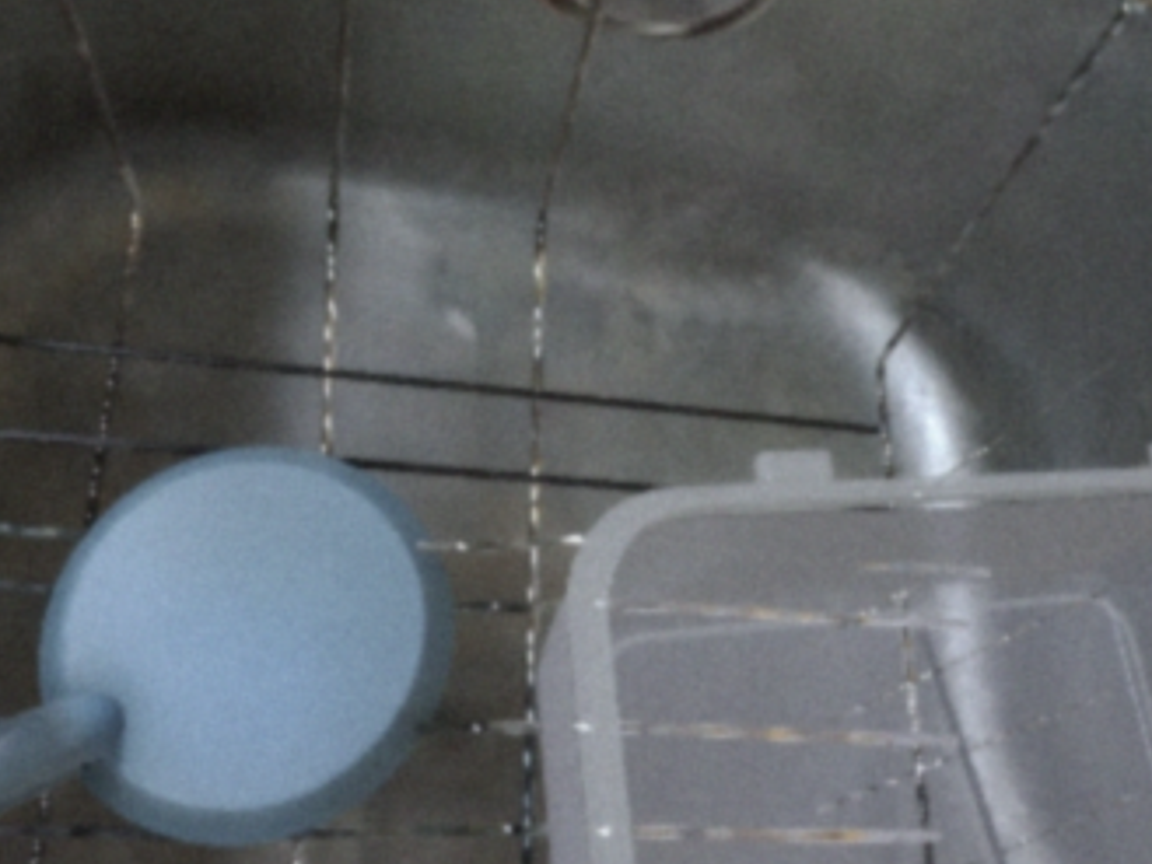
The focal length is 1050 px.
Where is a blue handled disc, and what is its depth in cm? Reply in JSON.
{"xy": [218, 655], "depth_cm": 21.1}
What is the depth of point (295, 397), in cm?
34.3
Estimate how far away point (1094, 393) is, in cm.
34.0
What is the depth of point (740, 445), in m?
0.379
